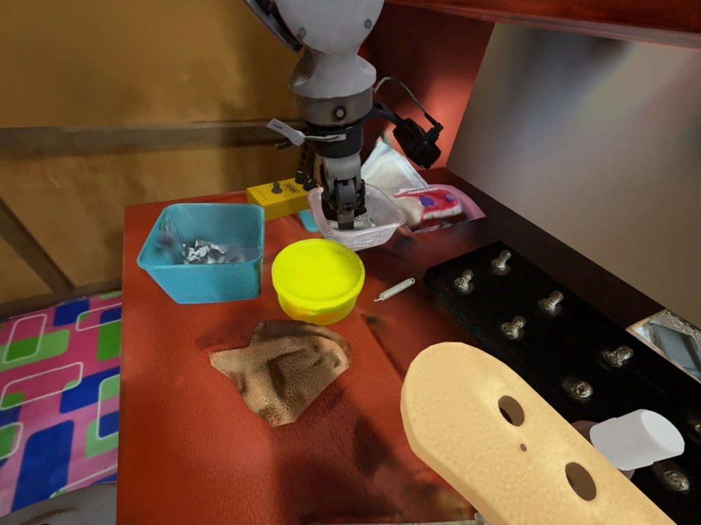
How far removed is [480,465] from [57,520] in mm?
813

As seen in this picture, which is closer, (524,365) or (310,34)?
(310,34)

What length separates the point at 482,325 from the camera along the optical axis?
27.7 cm

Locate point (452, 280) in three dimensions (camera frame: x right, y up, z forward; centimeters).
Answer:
(11.9, -2.1, 31.7)

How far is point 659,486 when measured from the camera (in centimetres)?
18.7

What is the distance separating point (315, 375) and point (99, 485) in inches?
27.82

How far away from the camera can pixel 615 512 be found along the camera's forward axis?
0.081 m

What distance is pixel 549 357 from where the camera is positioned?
0.251 m

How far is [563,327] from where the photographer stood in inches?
10.81

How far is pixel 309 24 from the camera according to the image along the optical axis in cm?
18.1

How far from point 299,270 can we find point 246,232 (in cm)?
11.4

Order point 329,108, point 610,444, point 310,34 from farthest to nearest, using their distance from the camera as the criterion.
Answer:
point 329,108 → point 310,34 → point 610,444

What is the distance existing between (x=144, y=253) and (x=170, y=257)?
0.046 meters

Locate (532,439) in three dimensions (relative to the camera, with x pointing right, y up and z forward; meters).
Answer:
(0.061, -0.059, 0.090)

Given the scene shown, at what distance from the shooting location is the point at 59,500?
1.759 feet

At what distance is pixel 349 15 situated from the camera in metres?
0.181

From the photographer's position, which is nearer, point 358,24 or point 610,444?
point 610,444
